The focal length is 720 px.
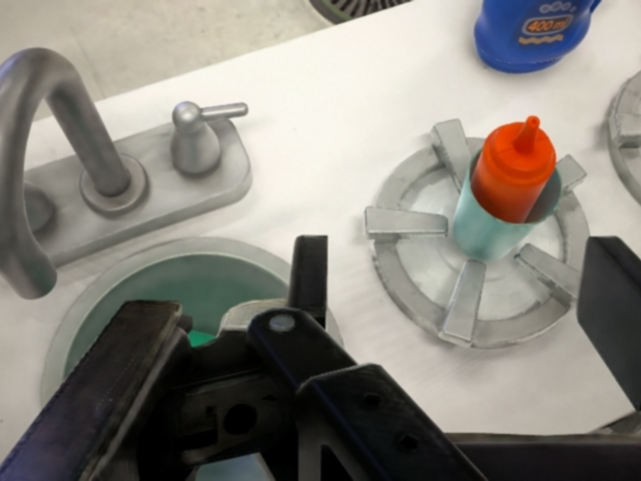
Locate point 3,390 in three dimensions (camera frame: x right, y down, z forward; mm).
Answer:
(-170, 80, 392)

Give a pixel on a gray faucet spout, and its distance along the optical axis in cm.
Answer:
(23,71), 27.8 cm

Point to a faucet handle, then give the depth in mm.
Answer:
(192,152), 404 mm

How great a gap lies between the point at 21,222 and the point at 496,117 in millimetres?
305

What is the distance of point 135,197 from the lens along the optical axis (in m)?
0.413

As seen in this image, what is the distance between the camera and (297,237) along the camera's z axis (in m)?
0.158

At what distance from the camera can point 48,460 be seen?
0.272 feet

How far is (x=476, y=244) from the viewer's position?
1.286ft

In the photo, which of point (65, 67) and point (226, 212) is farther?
point (226, 212)

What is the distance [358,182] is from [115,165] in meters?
0.144

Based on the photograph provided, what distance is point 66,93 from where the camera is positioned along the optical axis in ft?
1.041

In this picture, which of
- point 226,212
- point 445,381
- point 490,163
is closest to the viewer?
point 490,163

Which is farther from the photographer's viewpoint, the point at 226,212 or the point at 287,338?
the point at 226,212

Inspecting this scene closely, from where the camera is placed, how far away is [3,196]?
0.882 ft

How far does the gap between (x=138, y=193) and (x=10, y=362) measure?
4.50 inches

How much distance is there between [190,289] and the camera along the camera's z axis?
1.466 feet

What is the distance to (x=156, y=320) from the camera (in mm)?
111

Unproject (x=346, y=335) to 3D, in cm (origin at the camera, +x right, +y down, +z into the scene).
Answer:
(1.5, 5.4, 40.9)

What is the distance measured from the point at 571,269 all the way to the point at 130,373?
0.345 metres
